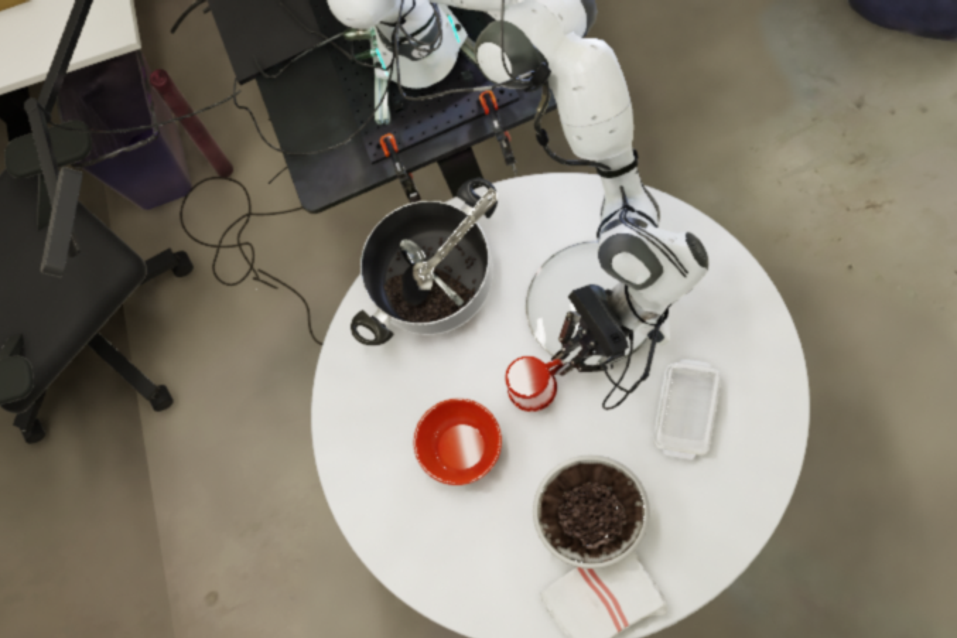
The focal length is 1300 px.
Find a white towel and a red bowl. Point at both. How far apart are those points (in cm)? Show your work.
White towel: at (611, 593), depth ≈ 227.8 cm
Red bowl: at (475, 437), depth ≈ 242.7 cm
Gap in the image plane ≈ 34.8 cm
Depth gap = 242.7 - 227.8 = 14.9 cm
Total distance = sqrt(gap in the image plane^2 + depth gap^2) = sqrt(34.8^2 + 14.9^2) = 37.9 cm
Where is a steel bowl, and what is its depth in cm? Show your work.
Pixel: (612, 471)
Opposite edges: (533, 512), (649, 512)
Size in the image = 649 - 533 = 116 px
Actual size ≈ 20.0 cm
Distance = focal length * actual size / size in the image = 1300 * 20.0 / 116 = 224.1 cm
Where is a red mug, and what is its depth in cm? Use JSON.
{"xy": [533, 379], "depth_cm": 232.5}
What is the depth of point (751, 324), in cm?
234.7
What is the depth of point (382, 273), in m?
2.55
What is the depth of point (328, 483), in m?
2.49
